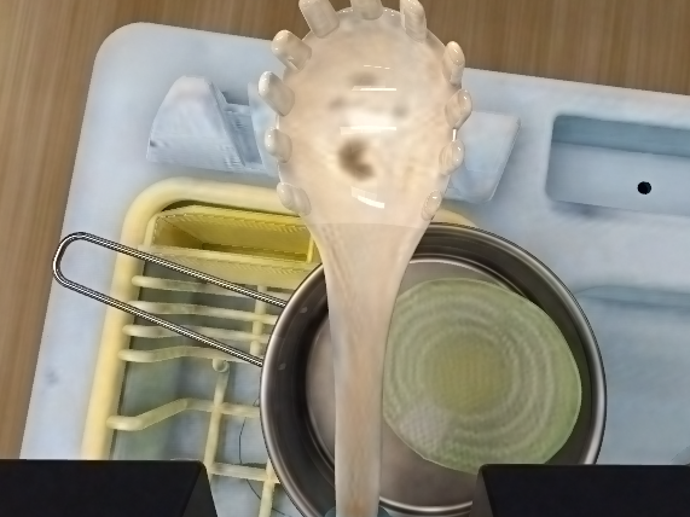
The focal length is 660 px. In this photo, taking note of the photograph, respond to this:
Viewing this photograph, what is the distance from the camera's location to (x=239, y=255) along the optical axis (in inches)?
8.93

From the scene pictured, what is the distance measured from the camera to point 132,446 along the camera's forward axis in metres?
0.251

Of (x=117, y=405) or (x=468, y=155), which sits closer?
(x=468, y=155)

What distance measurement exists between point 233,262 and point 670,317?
18.4 centimetres

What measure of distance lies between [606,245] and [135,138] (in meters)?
0.169

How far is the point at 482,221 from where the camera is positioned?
22.6cm

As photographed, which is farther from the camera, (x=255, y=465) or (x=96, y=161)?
(x=255, y=465)

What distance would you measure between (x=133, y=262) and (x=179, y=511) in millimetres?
191

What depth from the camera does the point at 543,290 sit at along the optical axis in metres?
0.197

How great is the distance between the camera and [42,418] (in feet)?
0.772

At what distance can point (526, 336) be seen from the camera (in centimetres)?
17.8

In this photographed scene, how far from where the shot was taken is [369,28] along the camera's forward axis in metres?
0.124

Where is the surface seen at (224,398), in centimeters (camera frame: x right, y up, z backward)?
(-4.9, -5.6, -27.8)

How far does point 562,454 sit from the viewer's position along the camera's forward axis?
0.201 meters

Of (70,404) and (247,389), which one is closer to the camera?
(70,404)

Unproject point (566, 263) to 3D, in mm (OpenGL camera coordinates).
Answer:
(76, -2, -223)

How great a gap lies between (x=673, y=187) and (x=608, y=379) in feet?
0.278
